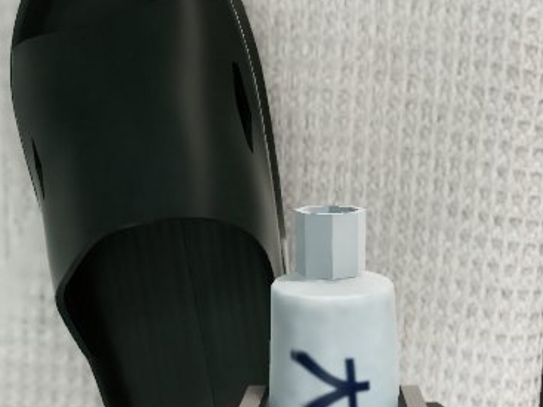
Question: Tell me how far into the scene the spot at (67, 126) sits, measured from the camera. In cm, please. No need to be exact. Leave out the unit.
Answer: 22

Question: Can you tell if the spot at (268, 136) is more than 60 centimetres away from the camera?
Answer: No

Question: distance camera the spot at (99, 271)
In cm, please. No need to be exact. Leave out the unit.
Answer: 26

